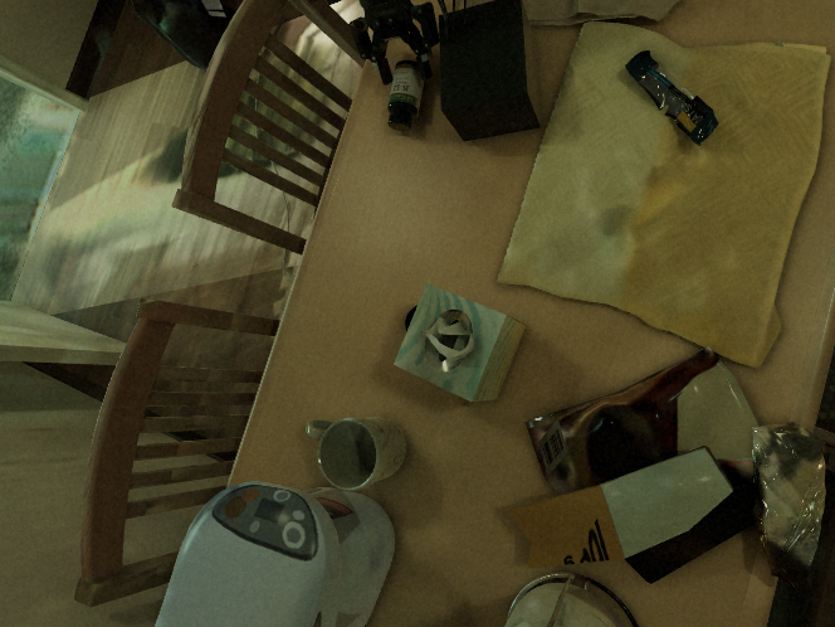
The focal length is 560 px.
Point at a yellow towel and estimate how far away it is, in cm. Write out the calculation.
Location: (636, 178)
Opposite edges: (635, 315), (723, 45)
Apparent span = √((723 − 635)² + (315 − 45)²) = 284 px
Physical span ≈ 38.3 cm
Depth = focal length × physical span ÷ apparent span = 560 × 38.3 ÷ 284 = 75.5 cm
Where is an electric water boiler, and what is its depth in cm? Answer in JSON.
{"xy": [318, 573], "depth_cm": 59.2}
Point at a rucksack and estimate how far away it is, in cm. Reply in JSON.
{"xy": [182, 8], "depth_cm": 194.1}
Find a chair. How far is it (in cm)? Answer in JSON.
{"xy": [209, 159], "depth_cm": 96.2}
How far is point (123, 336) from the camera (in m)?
2.085
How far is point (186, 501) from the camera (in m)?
1.017
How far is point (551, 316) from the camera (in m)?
0.776
